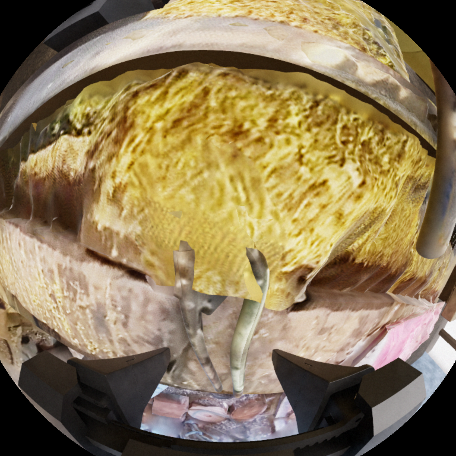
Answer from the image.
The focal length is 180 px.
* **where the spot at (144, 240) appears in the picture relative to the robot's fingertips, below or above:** above
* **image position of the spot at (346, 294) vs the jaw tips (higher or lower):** higher
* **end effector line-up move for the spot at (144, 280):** left 6 cm, up 5 cm
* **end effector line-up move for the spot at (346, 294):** right 14 cm, up 3 cm
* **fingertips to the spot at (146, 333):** 9 cm
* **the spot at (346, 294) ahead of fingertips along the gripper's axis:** 4 cm
